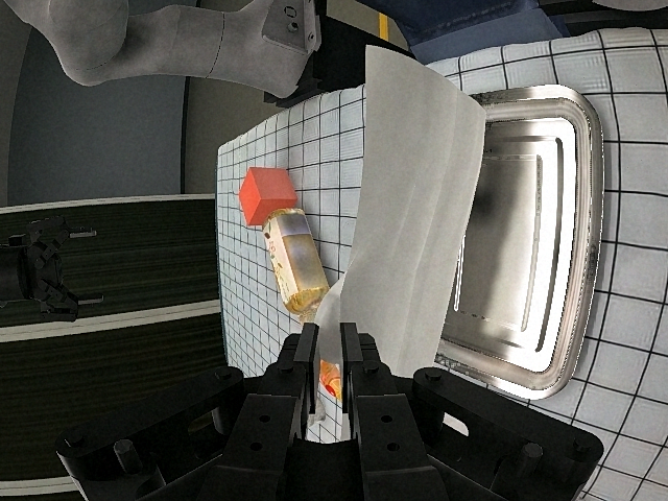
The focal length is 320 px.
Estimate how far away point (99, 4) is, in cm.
20.2
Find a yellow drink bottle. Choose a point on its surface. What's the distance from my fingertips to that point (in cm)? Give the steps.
Where the fingertips would meet: pixel (329, 349), depth ≈ 13.0 cm
Yellow drink bottle: pixel (286, 227), depth ≈ 45.5 cm
Forward = object depth - fingertip depth = 45.5 - 13.0 = 32.5 cm
Right of the fingertips ≈ -6.6 cm
Down from the fingertips ≈ -7.5 cm
Distance = sqrt(forward^2 + right^2 + down^2) = sqrt(32.5^2 + (-6.6)^2 + (-7.5)^2) = 34.0 cm
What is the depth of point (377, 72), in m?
0.116
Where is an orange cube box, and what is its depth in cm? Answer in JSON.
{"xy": [257, 194], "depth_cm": 47.8}
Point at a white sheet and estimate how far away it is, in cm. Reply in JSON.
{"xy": [394, 264], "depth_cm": 16.0}
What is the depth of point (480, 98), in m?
0.232
